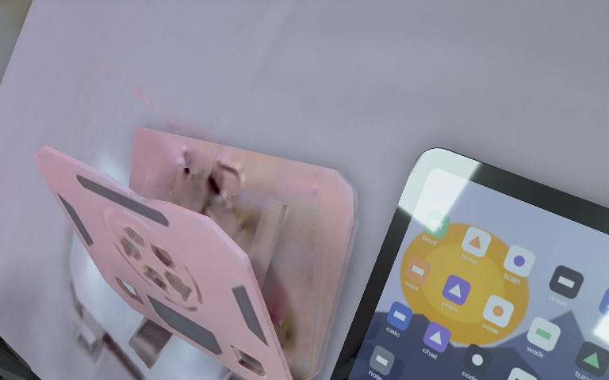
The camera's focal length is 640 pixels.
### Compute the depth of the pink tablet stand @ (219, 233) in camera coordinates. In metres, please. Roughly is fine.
0.24 m

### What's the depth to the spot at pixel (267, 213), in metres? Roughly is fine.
0.33 m

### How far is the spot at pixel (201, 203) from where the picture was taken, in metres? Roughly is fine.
0.37 m

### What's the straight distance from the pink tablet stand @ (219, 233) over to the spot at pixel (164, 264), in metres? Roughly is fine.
0.07 m

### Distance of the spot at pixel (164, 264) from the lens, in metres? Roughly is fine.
0.30 m

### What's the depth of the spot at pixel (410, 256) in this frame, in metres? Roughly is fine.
0.29 m

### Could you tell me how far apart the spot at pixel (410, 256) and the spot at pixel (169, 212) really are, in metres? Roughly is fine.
0.11 m

